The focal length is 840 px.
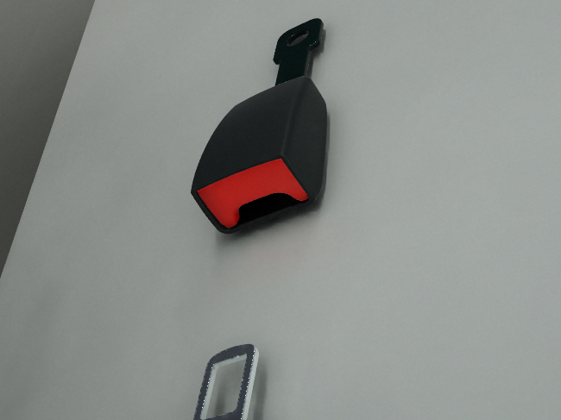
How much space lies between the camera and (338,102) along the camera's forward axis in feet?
1.340

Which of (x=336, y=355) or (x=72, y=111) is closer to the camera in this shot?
(x=336, y=355)

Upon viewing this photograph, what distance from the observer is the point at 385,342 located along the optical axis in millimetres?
284

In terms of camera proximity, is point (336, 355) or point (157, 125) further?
point (157, 125)

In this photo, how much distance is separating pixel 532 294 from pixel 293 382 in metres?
0.088

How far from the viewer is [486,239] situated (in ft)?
0.953

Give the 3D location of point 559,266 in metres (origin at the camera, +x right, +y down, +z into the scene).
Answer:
(0.089, 0.018, 0.264)

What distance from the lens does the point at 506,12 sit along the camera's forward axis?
0.381 meters

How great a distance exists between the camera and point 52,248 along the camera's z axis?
18.47 inches

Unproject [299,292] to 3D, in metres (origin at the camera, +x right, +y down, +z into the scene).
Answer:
(0.008, 0.032, 0.327)

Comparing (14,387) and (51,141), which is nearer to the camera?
(14,387)

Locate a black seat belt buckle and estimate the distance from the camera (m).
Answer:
(278, 125), 0.358 m

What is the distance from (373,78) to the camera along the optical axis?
0.406 metres

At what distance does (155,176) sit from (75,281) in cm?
7.2

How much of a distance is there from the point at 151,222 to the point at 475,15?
189 millimetres

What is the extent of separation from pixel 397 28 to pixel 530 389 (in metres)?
0.236

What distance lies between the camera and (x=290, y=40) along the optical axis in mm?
471

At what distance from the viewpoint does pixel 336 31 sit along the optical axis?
462mm
